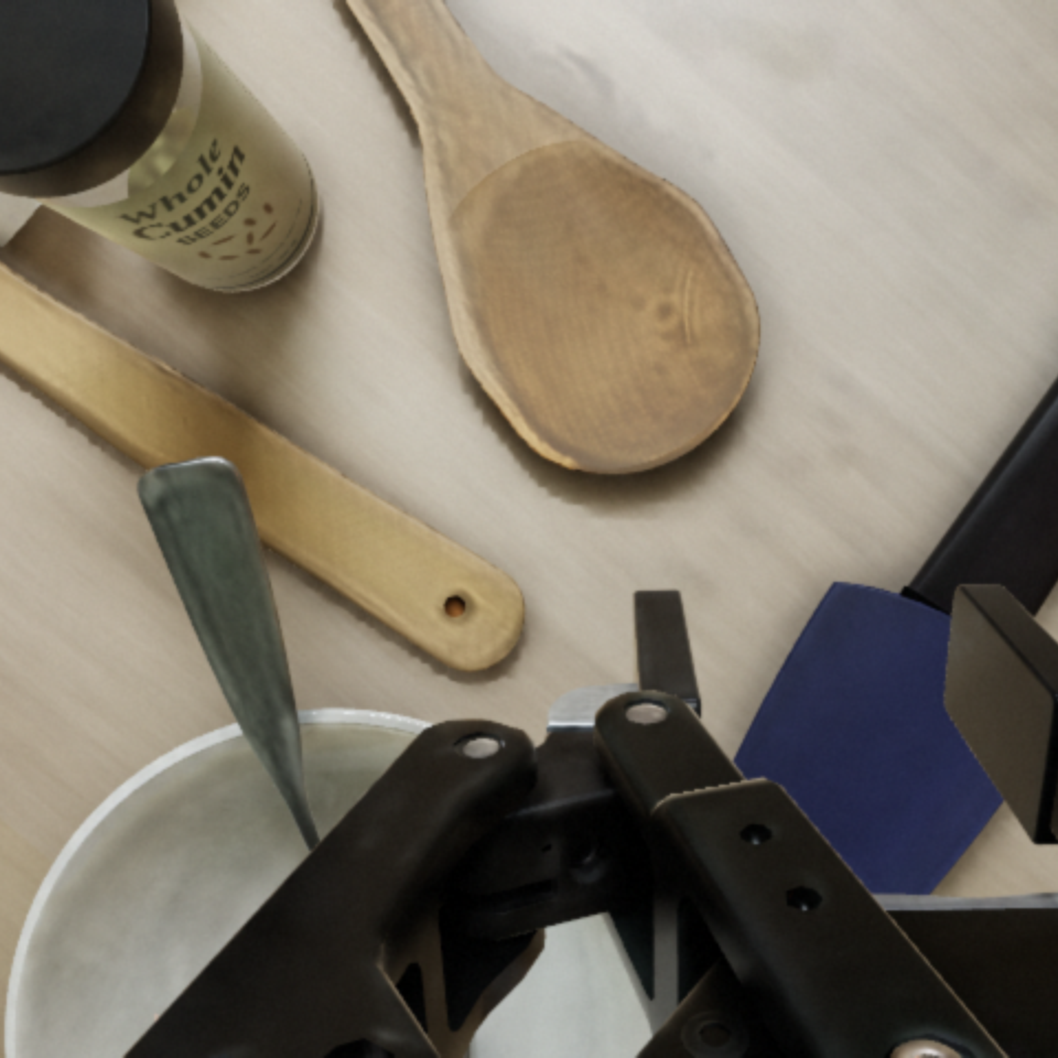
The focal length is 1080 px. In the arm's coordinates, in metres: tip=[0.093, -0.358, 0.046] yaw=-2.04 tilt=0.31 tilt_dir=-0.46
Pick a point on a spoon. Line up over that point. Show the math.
Spoon: at (232, 642)
Where the gripper would land: (724, 580)
Error right in the picture ≈ -0.110 m
Error up in the picture ≈ -0.005 m
Picture right, in the arm's axes = (cos(yaw), sin(yaw)) = (cos(-2.04), sin(-2.04)) = (-0.452, -0.892)
Picture up, in the arm's axes = (-sin(yaw), cos(yaw)) = (0.892, -0.452)
Move = error right × picture right + error up × picture up = -0.110 × (-0.452, -0.892) + (-0.005) × (0.892, -0.452) = (0.045, 0.100) m
Goal = tip + move = (0.093, -0.358) + (0.045, 0.100) = (0.138, -0.258) m
Length of the move = √(0.045² + 0.100²) = 0.110 m
Lined up before moving (within 0.02 m)? 0.110 ≥ 0.02, so no
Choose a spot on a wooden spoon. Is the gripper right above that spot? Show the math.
Wooden spoon: at (605, 298)
Where the gripper would land: (724, 580)
Error right in the picture ≈ -0.031 m
Error up in the picture ≈ 0.074 m
Picture right, in the arm's axes = (cos(yaw), sin(yaw)) = (cos(-2.04), sin(-2.04)) = (-0.452, -0.892)
Picture up, in the arm's axes = (-sin(yaw), cos(yaw)) = (0.892, -0.452)
Move = error right × picture right + error up × picture up = -0.031 × (-0.452, -0.892) + 0.074 × (0.892, -0.452) = (0.080, -0.006) m
Goal = tip + move = (0.093, -0.358) + (0.080, -0.006) = (0.173, -0.364) m
Length of the move = √(0.080² + (-0.006)²) = 0.080 m
Lined up (within 0.02 m)? 0.080 ≥ 0.02, so no
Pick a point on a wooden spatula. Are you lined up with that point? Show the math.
Wooden spatula: at (133, 402)
Where the gripper would land: (724, 580)
Error right in the picture ≈ -0.153 m
Error up in the picture ≈ 0.050 m
Picture right, in the arm's axes = (cos(yaw), sin(yaw)) = (cos(-2.04), sin(-2.04)) = (-0.452, -0.892)
Picture up, in the arm's axes = (-sin(yaw), cos(yaw)) = (0.892, -0.452)
Move = error right × picture right + error up × picture up = -0.153 × (-0.452, -0.892) + 0.050 × (0.892, -0.452) = (0.114, 0.114) m
Goal = tip + move = (0.093, -0.358) + (0.114, 0.114) = (0.207, -0.244) m
Length of the move = √(0.114² + 0.114²) = 0.161 m
Lined up (within 0.02 m)? 0.161 ≥ 0.02, so no
